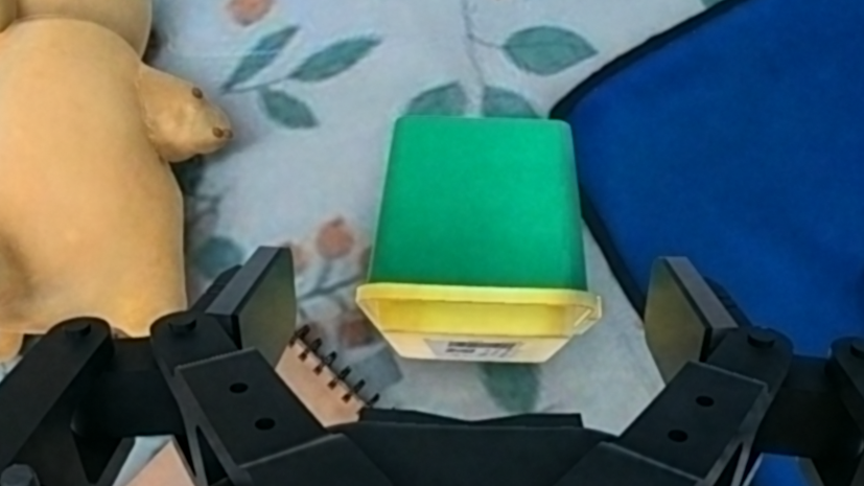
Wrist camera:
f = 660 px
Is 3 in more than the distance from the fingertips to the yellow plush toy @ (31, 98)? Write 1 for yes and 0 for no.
0
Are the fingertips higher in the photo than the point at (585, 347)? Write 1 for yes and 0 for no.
1
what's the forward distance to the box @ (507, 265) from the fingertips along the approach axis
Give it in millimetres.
40
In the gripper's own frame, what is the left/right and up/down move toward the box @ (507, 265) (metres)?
0.011 right and 0.013 down
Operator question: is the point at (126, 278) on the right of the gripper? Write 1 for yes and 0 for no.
0
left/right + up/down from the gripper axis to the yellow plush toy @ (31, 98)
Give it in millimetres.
155 left and 37 up
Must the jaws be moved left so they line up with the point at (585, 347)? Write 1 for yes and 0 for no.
0
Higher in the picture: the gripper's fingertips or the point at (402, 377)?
the gripper's fingertips
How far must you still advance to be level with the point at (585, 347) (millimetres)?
101
